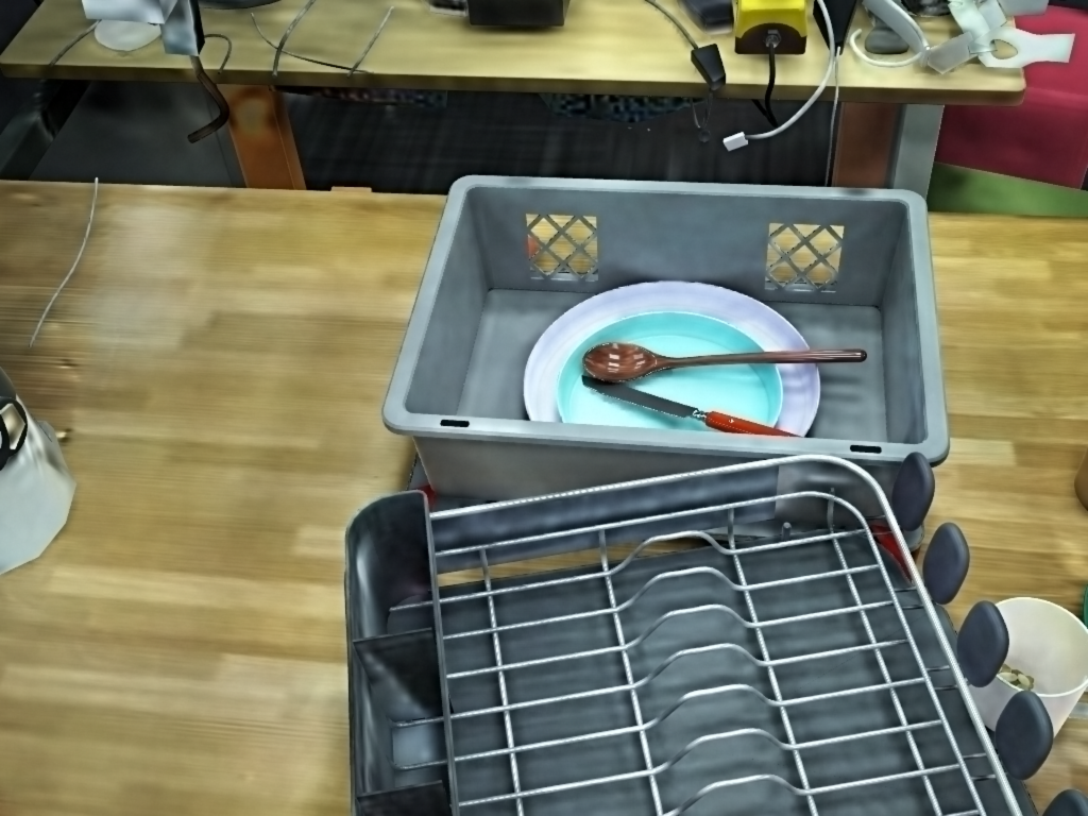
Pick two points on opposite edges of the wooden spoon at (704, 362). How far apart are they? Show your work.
True size ≈ 23.2 cm
Edge pixels: (582, 362), (862, 362)
Size in the image = 862 - 582 = 280 px
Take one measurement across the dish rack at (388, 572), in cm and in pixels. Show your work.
True size ≈ 5.6 cm
Edge pixels: (347, 654), (443, 652)
Size in the image = sqrt((443 - 347)^2 + (654 - 652)^2) = 96 px
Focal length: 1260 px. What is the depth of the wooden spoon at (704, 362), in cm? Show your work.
Depth = focal length * true size / size in the image = 1260 * 23.2 / 280 = 104.4 cm
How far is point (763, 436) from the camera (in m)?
0.871
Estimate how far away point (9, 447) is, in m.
0.911
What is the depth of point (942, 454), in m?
0.850
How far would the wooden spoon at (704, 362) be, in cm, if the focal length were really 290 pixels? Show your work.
Depth = focal length * true size / size in the image = 290 * 23.2 / 280 = 24.0 cm
